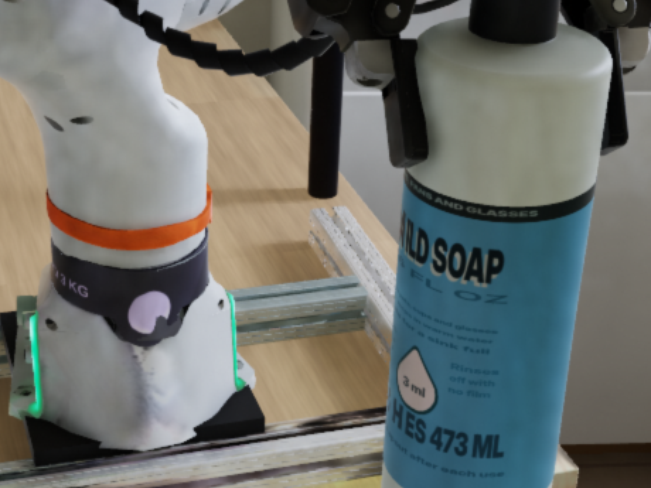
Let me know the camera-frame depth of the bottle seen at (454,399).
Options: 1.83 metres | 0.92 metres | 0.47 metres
0.47 metres
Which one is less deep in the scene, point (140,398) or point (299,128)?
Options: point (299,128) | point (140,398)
point (140,398)
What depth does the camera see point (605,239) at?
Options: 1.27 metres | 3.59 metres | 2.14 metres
2.14 metres
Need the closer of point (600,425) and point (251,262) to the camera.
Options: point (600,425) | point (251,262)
point (251,262)
